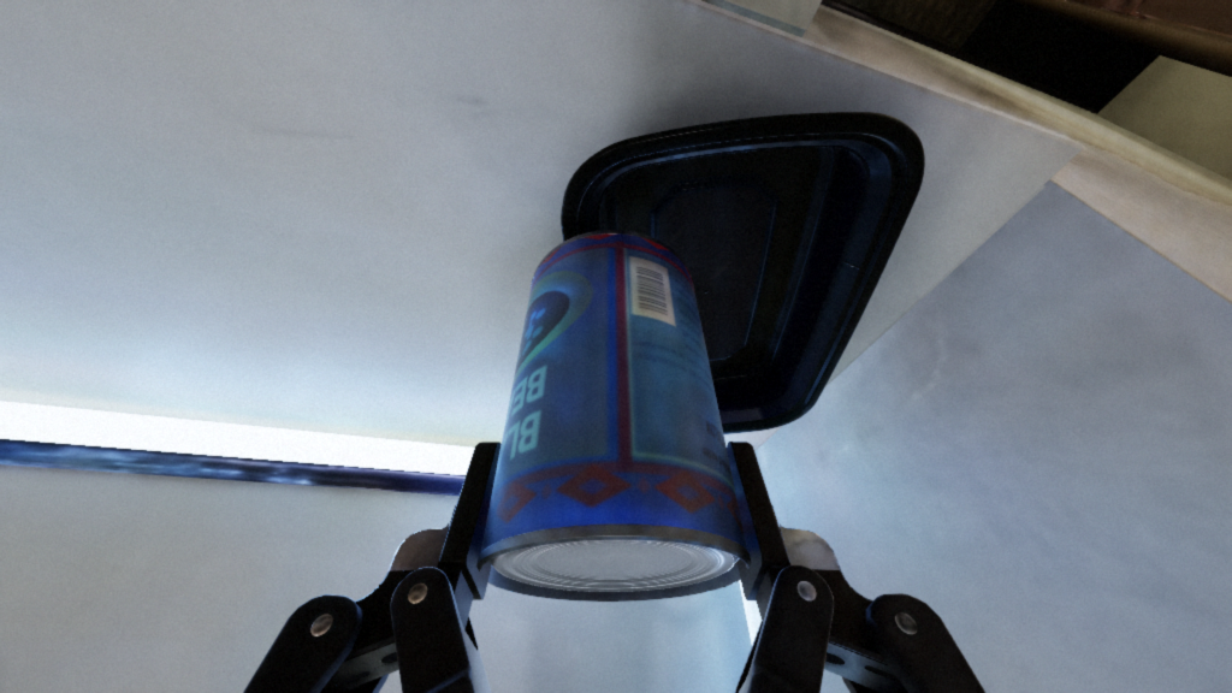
* **the blue can at (637, 521) physical width (millimeters):** 65
* **depth at the blue can at (637, 521) (millimeters):** 87
* **length (the blue can at (637, 521)) (millimeters):** 128
